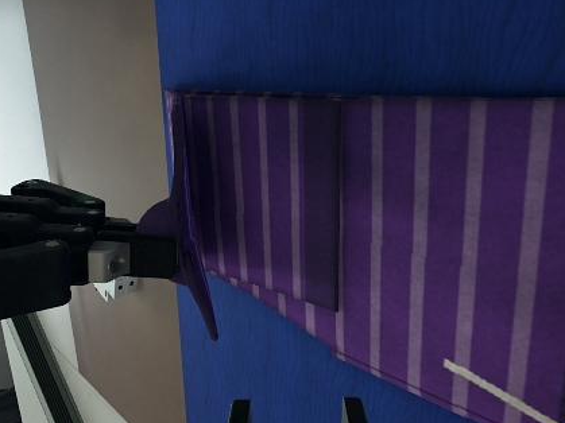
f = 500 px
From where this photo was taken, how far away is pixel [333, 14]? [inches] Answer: 10.5 in
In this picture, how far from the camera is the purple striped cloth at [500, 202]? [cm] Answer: 21.5 cm
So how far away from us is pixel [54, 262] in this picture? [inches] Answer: 8.2 in
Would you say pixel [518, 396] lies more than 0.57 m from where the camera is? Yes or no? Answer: no
